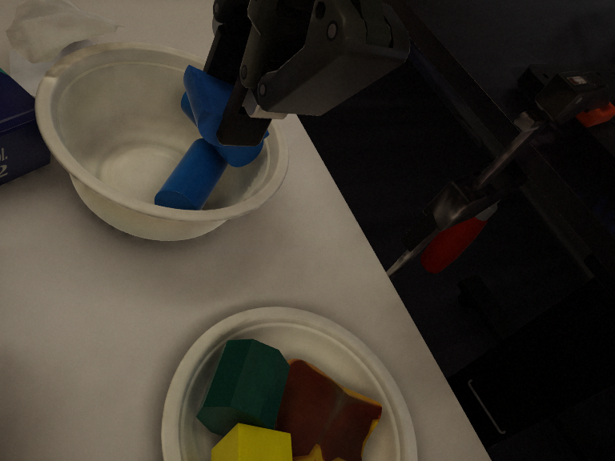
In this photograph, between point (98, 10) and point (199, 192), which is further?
point (98, 10)

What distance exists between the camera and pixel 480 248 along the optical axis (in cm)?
173.6

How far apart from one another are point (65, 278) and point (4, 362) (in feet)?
0.187

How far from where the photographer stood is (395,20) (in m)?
0.173

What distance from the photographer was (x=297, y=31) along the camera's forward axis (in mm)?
206

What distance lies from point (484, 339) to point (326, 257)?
122.7cm

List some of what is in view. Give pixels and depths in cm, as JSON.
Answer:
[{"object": "dark green block", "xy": [230, 402], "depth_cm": 25.9}]

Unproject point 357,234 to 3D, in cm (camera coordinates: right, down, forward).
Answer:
(4.0, 0.3, 42.8)

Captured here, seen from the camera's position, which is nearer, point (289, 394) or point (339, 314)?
point (289, 394)

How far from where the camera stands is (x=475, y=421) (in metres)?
0.492

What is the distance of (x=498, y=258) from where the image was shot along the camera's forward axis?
1.740 m

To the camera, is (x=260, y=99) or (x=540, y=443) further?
(x=540, y=443)

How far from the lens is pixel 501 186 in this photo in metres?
0.352

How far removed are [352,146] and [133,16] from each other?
1.348 m

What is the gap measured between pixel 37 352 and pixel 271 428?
0.418ft

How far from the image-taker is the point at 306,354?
336mm

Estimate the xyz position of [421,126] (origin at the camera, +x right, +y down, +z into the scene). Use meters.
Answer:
(0.438, -0.398, 2.049)

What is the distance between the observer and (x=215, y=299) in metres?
0.338
